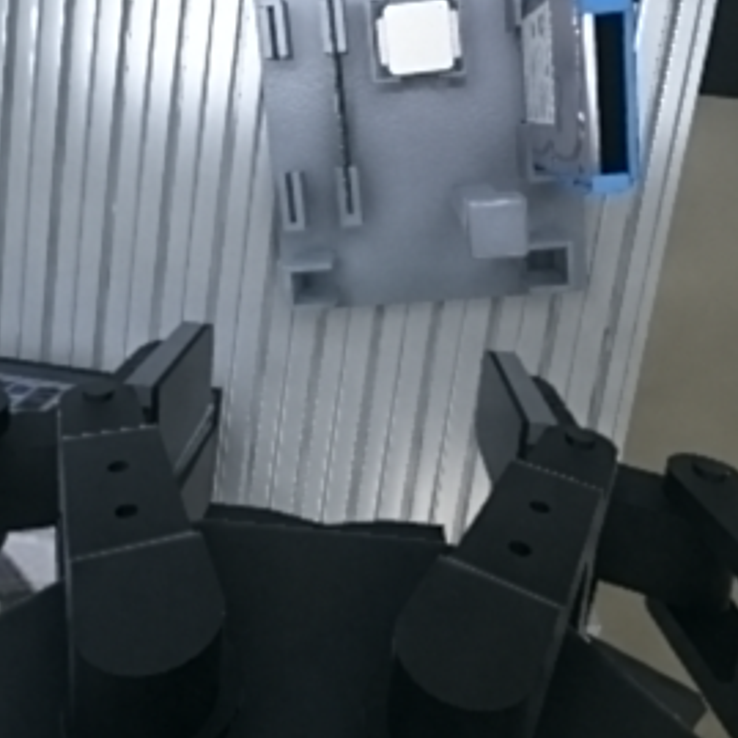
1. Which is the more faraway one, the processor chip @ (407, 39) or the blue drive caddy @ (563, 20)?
The processor chip
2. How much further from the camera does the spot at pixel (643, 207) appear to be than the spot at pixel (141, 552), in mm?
347mm
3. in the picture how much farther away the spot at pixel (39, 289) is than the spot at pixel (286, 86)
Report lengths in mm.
75mm
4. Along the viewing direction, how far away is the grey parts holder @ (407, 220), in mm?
422mm
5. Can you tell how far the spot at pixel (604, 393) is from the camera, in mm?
470mm
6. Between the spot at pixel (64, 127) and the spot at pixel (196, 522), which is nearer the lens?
The spot at pixel (196, 522)
